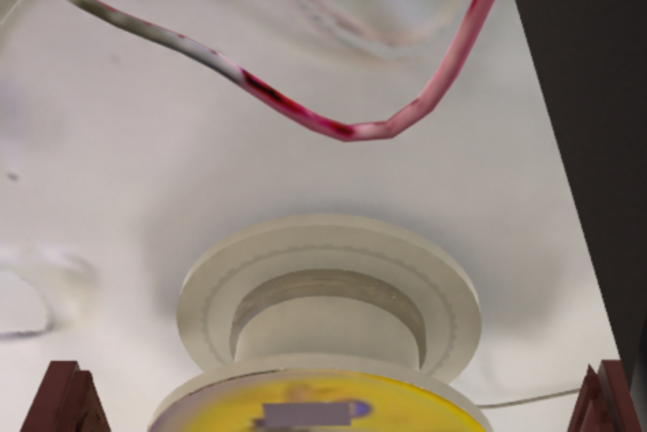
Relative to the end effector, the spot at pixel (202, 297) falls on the left.
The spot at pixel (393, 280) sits 0.022 m from the gripper's fingertips.
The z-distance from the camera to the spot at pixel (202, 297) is 0.125 m.
